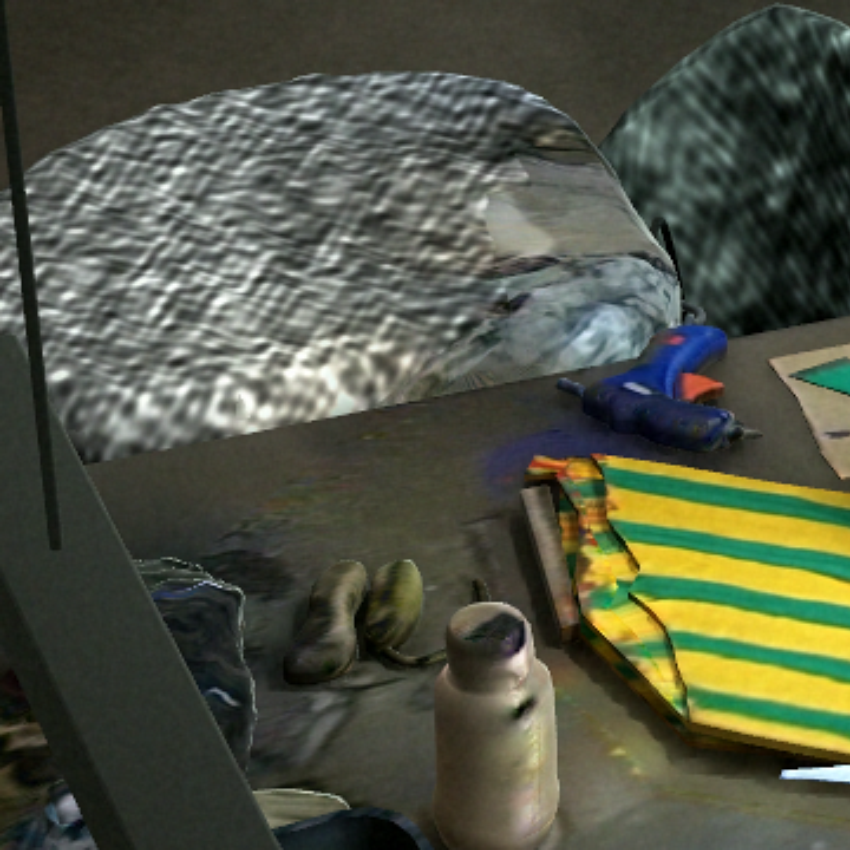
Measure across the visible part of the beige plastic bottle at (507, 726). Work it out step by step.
Actual span ≈ 6.8 cm
Opposite edges: (434, 726), (554, 726)
Span in the image = 554 - 434 = 120 px
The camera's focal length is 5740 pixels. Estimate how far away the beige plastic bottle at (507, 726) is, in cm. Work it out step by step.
Distance from the camera = focal length · actual span / span in the image = 5740 · 6.8 / 120 = 325.3 cm
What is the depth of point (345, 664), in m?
3.440
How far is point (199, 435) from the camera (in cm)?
368.1
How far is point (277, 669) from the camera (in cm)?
345.7
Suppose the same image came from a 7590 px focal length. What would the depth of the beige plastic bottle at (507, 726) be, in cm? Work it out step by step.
Distance from the camera = focal length · actual span / span in the image = 7590 · 6.8 / 120 = 430.1 cm
